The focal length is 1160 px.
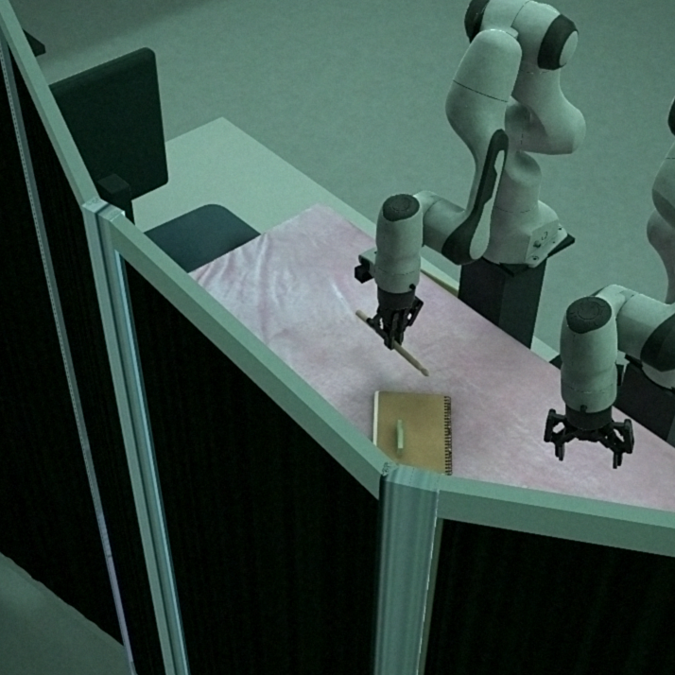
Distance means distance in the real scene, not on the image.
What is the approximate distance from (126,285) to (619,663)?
2.017ft

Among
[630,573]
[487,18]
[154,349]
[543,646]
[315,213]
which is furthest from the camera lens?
[315,213]

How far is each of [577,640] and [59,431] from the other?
1.380 m

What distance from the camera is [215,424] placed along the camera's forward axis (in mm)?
1192

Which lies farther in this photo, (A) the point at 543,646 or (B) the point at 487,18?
(B) the point at 487,18

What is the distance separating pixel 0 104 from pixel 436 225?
2.776 feet

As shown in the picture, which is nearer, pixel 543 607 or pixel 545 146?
pixel 543 607

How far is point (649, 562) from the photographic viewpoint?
36.97 inches

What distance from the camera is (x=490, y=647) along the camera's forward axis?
1068 millimetres

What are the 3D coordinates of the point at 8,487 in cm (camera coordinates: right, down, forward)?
(-71.6, 32.6, 253.4)

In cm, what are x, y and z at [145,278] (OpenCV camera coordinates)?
(-19.3, -5.9, 116.7)

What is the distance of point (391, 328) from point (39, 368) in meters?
0.683

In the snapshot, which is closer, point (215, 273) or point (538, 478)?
point (538, 478)

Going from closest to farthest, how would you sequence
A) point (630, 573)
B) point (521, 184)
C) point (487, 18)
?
point (630, 573) < point (487, 18) < point (521, 184)

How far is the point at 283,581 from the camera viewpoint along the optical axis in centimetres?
123.9

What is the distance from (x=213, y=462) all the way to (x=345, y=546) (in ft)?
0.764

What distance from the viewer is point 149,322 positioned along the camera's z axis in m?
1.215

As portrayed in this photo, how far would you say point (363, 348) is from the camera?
247.4 cm

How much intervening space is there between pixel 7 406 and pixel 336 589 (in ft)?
4.362

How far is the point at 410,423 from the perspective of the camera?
7.574 feet

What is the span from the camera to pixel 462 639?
106.6 centimetres

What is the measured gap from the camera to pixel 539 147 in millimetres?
2454

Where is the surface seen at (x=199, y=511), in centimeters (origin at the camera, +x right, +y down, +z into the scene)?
(-16.0, 20.3, 135.5)
